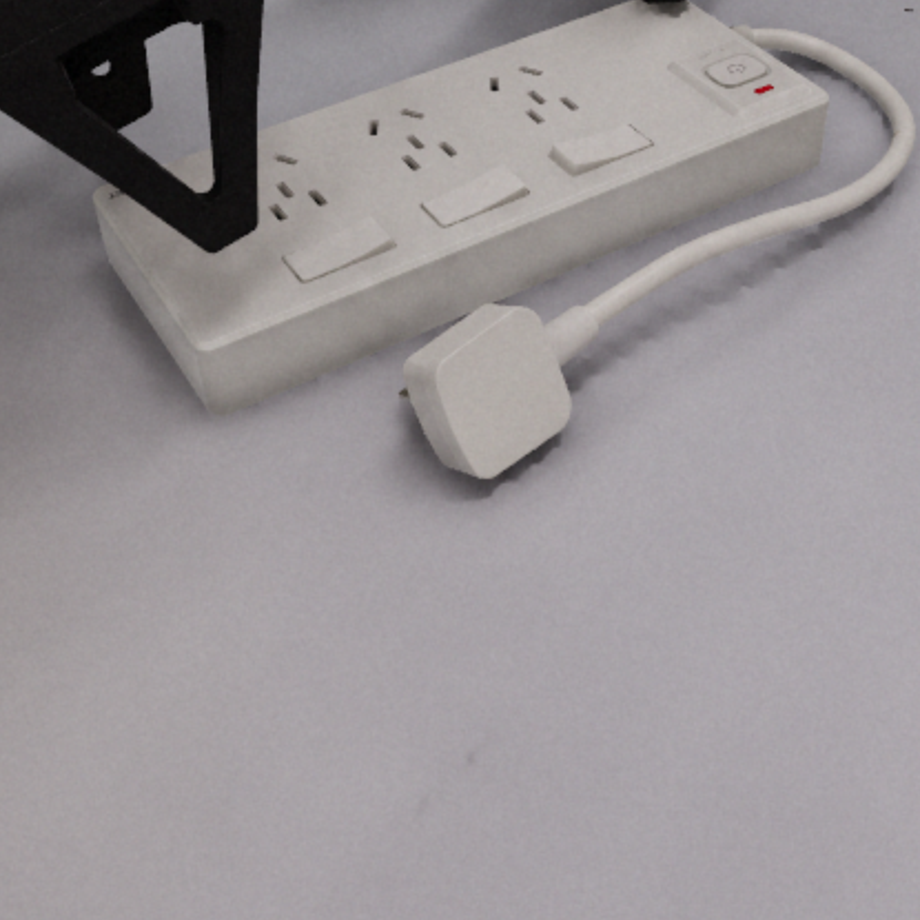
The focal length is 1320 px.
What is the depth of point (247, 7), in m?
0.29
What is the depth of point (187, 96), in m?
0.47
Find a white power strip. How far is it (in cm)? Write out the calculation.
Position in the image: (417, 236)
Opposite edges: (142, 308), (802, 75)
Apparent size = √((802 - 142)² + (308 - 75)²) = 700 px
Real size ≈ 21.3 cm
Distance = focal length · real size / apparent size = 1320 · 21.3 / 700 = 40.2 cm
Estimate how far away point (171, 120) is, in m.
0.46
